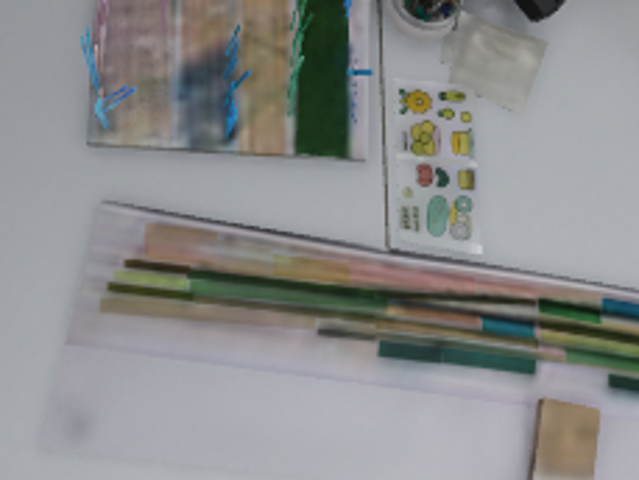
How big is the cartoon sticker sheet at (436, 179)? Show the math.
Actual size ≈ 14.3 cm
Edge pixels: (432, 81), (440, 248)
Apparent size = √((440 - 432)² + (248 - 81)²) = 167 px
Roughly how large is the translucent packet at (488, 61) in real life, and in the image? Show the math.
Actual size ≈ 8.5 cm
Edge pixels: (441, 44), (535, 78)
Apparent size = √((535 - 441)² + (78 - 44)²) = 100 px
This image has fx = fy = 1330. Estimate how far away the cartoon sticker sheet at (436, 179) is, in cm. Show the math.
Depth = focal length · actual size / apparent size = 1330 · 14.3 / 167 = 113.9 cm
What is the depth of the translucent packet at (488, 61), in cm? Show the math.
Depth = focal length · actual size / apparent size = 1330 · 8.5 / 100 = 113.0 cm
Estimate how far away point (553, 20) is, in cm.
113.7
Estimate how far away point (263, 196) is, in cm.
104.9
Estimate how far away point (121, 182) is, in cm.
102.9
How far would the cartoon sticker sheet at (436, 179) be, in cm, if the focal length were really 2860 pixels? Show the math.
Depth = focal length · actual size / apparent size = 2860 · 14.3 / 167 = 244.9 cm
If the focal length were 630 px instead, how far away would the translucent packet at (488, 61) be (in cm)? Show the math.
Depth = focal length · actual size / apparent size = 630 · 8.5 / 100 = 53.5 cm
